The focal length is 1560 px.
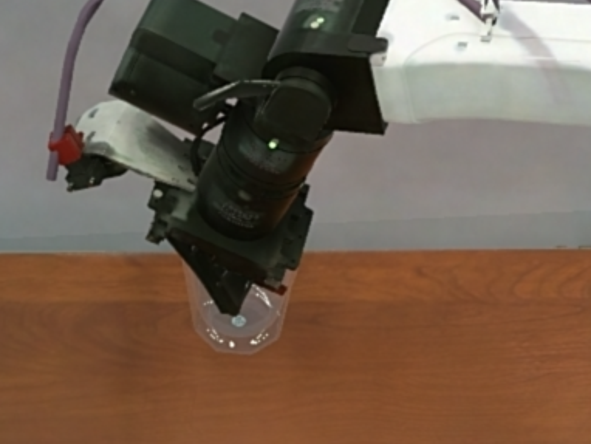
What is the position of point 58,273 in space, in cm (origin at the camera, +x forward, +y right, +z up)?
(118.8, -17.9, -3.9)

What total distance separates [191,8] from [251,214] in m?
0.13

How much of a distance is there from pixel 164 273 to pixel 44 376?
124 mm

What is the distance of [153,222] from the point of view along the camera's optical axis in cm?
94.5

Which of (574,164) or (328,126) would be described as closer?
(328,126)

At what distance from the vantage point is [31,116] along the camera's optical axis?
1.15 meters

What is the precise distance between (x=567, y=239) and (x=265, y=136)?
463mm

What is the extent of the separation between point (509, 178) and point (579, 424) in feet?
0.68

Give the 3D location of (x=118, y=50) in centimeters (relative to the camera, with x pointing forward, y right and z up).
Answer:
(109.8, -12.3, 11.9)

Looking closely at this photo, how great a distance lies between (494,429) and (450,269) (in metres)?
0.14

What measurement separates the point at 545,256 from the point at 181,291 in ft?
0.93

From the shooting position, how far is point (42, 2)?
1062 mm

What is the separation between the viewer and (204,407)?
1119 mm

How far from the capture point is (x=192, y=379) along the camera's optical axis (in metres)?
1.13

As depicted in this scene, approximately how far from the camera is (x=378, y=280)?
1191mm

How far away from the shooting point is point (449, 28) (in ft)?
2.62

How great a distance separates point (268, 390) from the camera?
3.703 feet

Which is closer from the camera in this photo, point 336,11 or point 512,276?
point 336,11

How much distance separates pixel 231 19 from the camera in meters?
0.88

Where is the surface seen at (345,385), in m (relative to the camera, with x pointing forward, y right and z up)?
(1.133, 0.037, -0.120)
